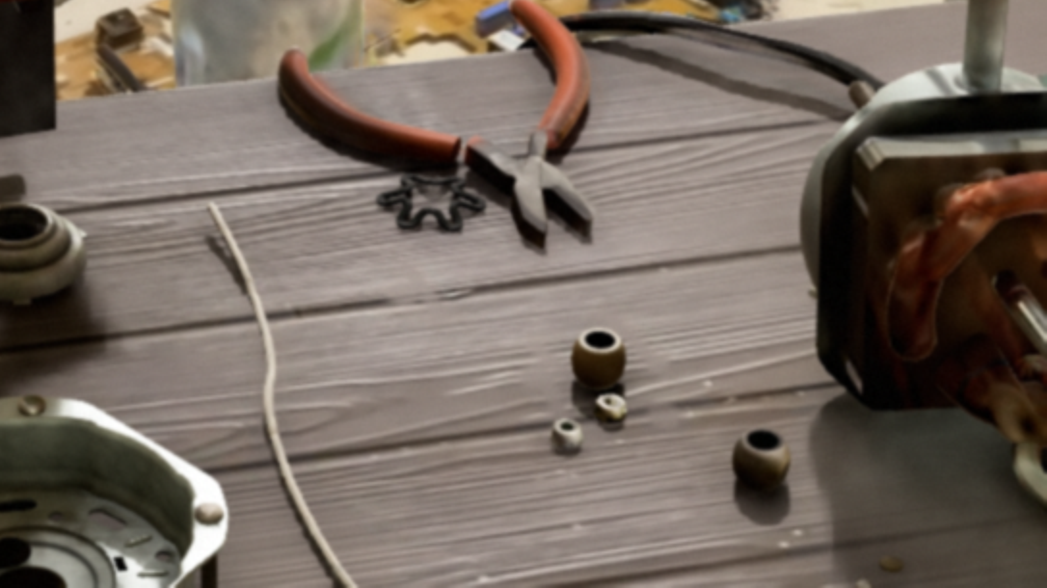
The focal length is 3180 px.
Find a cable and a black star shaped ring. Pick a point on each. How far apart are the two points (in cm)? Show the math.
Cable: pixel (608, 16), depth ≈ 105.3 cm
Black star shaped ring: pixel (456, 184), depth ≈ 97.6 cm
Offset across the image ≈ 7.7 cm
Depth offset = 105.3 - 97.6 = 7.7 cm
Total distance = √(offset across the image² + depth offset²) = √(7.7² + 7.7²) = 10.9 cm
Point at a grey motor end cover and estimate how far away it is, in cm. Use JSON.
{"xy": [18, 454], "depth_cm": 83.2}
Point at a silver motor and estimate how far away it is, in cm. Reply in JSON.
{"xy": [907, 330], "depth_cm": 83.4}
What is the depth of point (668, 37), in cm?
106.1
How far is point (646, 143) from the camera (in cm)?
100.3
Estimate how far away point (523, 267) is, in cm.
94.3
